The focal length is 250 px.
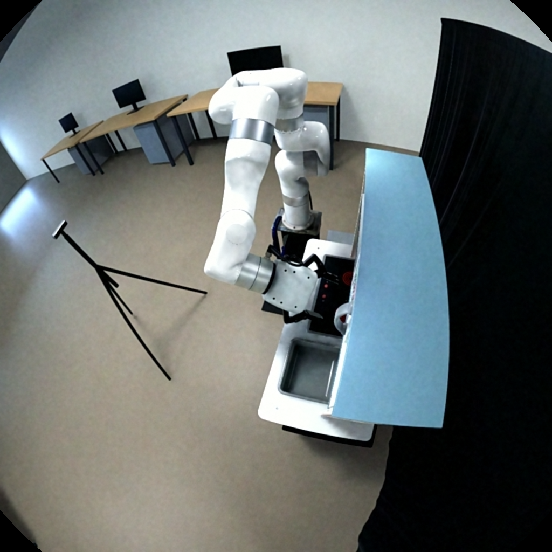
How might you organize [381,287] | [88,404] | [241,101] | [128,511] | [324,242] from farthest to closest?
1. [88,404]
2. [128,511]
3. [324,242]
4. [241,101]
5. [381,287]

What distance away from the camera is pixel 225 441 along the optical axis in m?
1.187

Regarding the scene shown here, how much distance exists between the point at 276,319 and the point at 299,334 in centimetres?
90.3

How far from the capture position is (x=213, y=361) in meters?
1.462

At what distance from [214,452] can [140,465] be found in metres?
0.553

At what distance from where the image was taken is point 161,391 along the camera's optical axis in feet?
4.520

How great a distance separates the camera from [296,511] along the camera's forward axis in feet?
3.005

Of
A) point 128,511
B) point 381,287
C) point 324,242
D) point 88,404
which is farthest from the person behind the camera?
point 88,404

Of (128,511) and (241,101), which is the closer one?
(241,101)

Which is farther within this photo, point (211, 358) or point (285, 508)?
point (211, 358)

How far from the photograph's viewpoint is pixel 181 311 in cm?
168.4

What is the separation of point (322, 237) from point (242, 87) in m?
1.556

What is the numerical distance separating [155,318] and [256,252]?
915 mm

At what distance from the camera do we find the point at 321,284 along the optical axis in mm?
745

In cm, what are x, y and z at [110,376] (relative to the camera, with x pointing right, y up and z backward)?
(-122.4, -74.2, -145.4)

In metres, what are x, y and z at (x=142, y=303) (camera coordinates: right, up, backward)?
(-1.055, -0.219, -1.762)

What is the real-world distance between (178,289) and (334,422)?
5.123 feet

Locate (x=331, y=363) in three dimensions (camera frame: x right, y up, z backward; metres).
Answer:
(0.158, -0.250, -0.670)

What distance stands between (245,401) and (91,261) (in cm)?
110.9

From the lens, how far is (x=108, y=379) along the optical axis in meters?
1.443

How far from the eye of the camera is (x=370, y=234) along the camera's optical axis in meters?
0.337

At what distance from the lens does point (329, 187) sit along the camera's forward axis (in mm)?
2194

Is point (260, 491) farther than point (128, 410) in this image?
No
